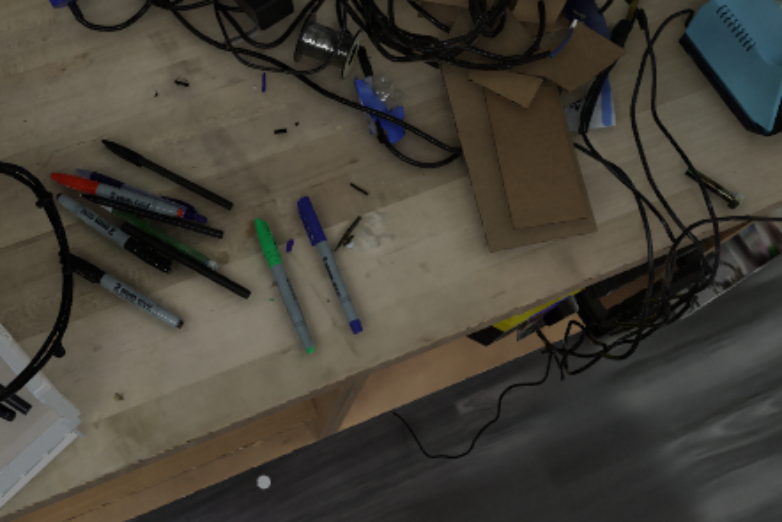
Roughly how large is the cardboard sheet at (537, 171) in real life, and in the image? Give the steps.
True span ≈ 11.9 cm
Opposite edges: (523, 108), (550, 224)
Span in the image = √((550 - 523)² + (224 - 108)²) = 119 px
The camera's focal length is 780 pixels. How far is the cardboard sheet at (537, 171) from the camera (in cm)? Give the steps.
Depth = focal length · true span / span in the image = 780 · 11.9 / 119 = 78.0 cm
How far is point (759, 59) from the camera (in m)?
0.752
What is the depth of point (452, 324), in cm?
71.1
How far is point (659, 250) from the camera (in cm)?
74.7
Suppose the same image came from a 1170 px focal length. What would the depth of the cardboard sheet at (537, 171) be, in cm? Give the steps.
Depth = focal length · true span / span in the image = 1170 · 11.9 / 119 = 117.0 cm
